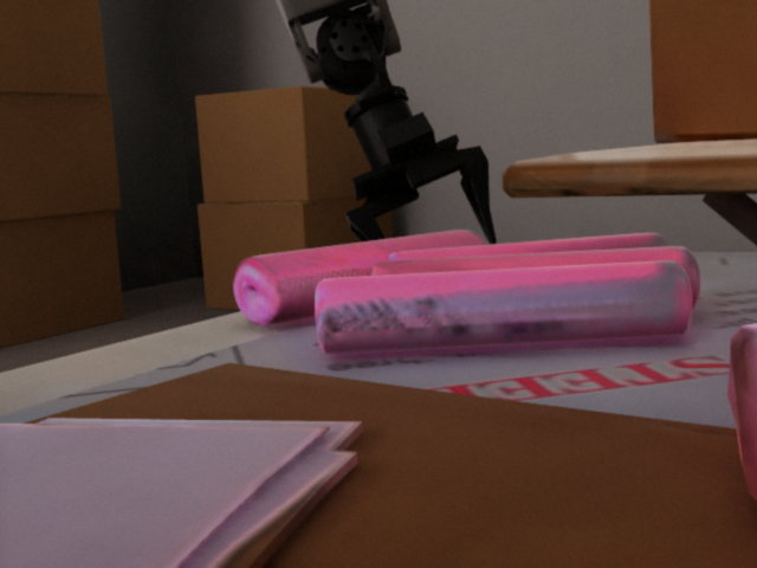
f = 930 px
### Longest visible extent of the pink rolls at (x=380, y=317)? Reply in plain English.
It's 12.0 centimeters long.

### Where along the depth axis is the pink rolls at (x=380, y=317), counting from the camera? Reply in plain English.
Looks like 29.5 centimeters.

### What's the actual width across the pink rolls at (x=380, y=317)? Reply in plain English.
I'd say 2.5 centimeters.

